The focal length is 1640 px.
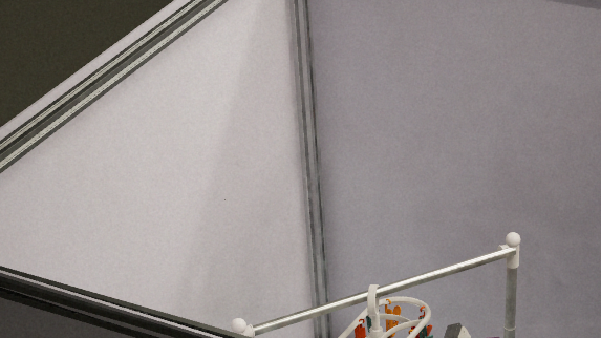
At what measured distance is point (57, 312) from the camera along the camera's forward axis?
2148mm

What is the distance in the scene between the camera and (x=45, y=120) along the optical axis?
2558 millimetres

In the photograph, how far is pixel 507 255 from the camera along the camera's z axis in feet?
10.09

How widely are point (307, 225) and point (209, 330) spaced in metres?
1.49

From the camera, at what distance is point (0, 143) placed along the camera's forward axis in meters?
2.50

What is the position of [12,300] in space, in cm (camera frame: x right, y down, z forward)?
(-38.5, 17.6, 218.4)

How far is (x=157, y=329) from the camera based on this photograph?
2065 mm

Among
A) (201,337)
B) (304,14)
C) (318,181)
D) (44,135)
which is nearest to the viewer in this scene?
(201,337)

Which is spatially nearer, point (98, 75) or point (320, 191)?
point (98, 75)

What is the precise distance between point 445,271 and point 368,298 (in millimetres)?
162

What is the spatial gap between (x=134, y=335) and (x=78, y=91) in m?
0.67

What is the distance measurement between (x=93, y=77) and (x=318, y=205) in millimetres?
925

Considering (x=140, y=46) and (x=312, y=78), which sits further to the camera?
(x=312, y=78)

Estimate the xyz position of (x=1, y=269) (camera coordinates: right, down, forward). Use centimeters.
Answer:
(-40.2, 13.5, 219.9)

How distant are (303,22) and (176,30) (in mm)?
477

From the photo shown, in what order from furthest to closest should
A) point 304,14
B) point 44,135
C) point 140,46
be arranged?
point 304,14
point 140,46
point 44,135

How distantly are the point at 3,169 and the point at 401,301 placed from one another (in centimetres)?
96.3

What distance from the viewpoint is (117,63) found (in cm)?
271.3

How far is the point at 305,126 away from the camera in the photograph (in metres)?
3.41

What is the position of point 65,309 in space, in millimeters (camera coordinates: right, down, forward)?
(-308, 184, 2146)

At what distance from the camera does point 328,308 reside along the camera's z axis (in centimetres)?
295.0

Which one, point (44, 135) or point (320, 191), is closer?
point (44, 135)

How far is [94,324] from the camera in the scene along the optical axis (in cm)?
212.2
